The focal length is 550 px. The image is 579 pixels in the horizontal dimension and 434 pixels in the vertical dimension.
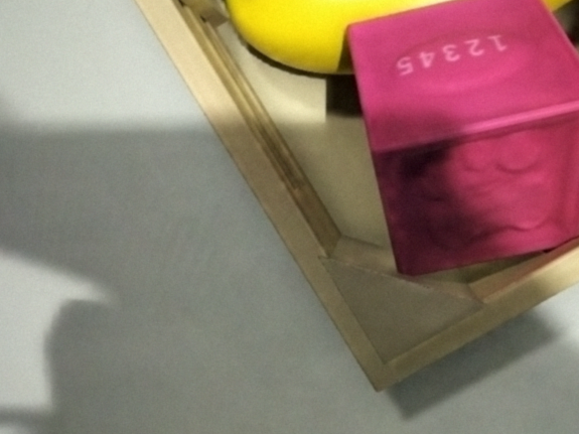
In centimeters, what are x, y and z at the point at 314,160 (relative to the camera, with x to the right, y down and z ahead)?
(1.0, -2.0, 20.1)

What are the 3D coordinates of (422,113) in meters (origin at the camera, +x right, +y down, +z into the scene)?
(0.032, -0.025, 0.129)

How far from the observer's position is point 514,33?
139 mm

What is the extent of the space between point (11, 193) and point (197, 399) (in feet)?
0.346

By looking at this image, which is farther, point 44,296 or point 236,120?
point 44,296

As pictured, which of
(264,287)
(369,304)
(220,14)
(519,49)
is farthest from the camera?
(264,287)

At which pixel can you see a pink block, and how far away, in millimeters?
(502, 129), 120 millimeters

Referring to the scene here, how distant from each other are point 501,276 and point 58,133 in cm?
16.7

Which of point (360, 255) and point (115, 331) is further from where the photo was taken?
point (115, 331)

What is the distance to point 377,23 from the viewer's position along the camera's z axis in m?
0.155

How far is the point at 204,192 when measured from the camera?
214 millimetres

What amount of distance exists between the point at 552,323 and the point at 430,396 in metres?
0.054

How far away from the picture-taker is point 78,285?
0.741 feet

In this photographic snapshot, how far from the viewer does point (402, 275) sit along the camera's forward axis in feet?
0.518

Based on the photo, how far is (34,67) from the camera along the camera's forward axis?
0.219 meters

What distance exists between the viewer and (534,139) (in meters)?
0.124

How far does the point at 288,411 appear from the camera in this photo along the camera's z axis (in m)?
0.218

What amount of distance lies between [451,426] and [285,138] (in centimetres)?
12.7
